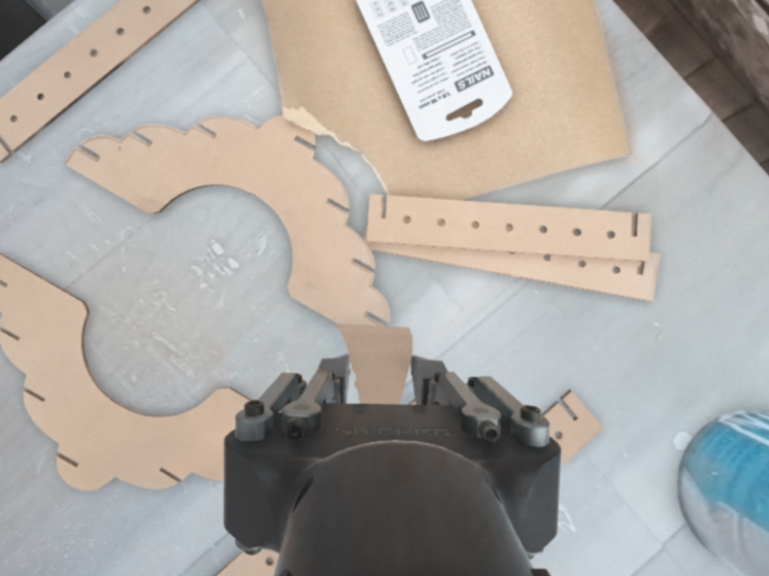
Q1. How far is the white blister card pack seen at (439, 18) displaced sideways from the gripper fingers?
A1. Estimate: 4.3 centimetres right.

Q2. Left or right: where is the holed strip seen at (32, 114) relative to the jaws?
A2. Should be left.

Q3. What's the remaining forward stroke to the holed strip seen at (32, 114)?
A3. Approximately 6.7 centimetres.

Q4. which way in the cam pic up or down so the jaws face the brown holed strip seen at (560, 272)
A4. Nudge it up.

Q5. Need the left-right offset of the brown holed strip seen at (560, 272) wrt the fingertips.
A5. For the brown holed strip seen at (560, 272): 12.8 centimetres right.

Q6. Per the end effector's camera, does it need to go up or down to point at the holed strip seen at (32, 114)?
A6. Shift up.

